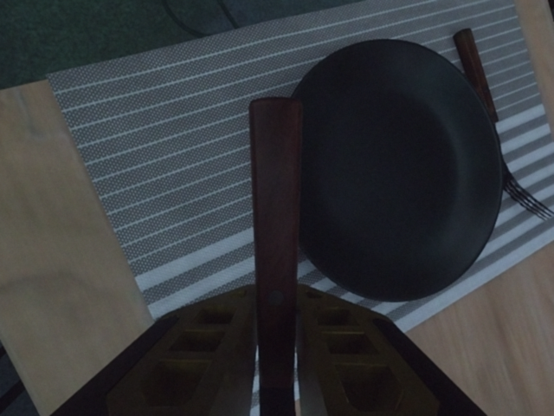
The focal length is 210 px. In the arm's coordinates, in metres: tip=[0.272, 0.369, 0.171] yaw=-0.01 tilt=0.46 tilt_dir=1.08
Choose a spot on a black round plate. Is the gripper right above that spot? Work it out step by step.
Black round plate: pixel (372, 161)
Where the gripper would land: (256, 254)
Error right in the image ~ 0.099 m
Error up in the image ~ 0.079 m
Image right, in the arm's axes = (cos(yaw), sin(yaw)) = (cos(-0.01), sin(-0.01)) = (1.000, -0.010)
Image up, in the arm's axes = (-sin(yaw), cos(yaw)) = (0.010, 1.000)
Move = error right * image right + error up * image up = 0.099 * (1.000, -0.010) + 0.079 * (0.010, 1.000) = (0.100, 0.078) m
Goal = tip + move = (0.272, 0.369) + (0.100, 0.078) = (0.372, 0.447) m
Distance to move = sqrt(0.100**2 + 0.078**2) = 0.127 m
Lined up (within 0.02 m)? 0.127 >= 0.02, so no
